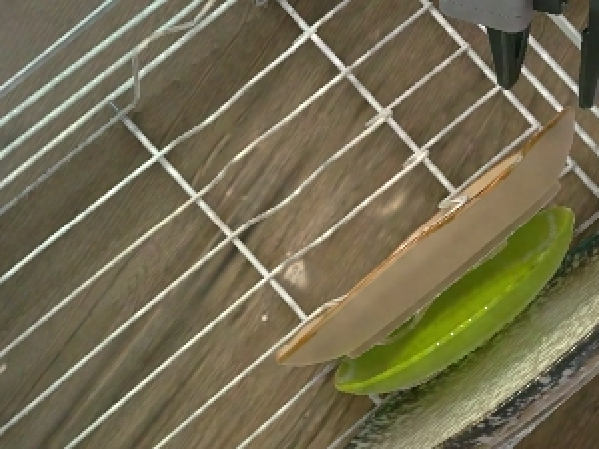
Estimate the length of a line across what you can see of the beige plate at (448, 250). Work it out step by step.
Actual size ≈ 16.9 cm
Edge pixels: (307, 365), (572, 140)
Size in the image = √((572 - 307)² + (365 - 140)²) = 348 px
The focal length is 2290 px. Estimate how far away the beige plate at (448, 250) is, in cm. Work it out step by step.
Depth = focal length × actual size / size in the image = 2290 × 16.9 / 348 = 111.2 cm
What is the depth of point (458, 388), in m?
1.20
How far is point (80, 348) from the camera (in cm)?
123.0
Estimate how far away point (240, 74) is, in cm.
127.4
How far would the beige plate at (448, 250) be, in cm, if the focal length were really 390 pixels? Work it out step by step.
Depth = focal length × actual size / size in the image = 390 × 16.9 / 348 = 18.9 cm
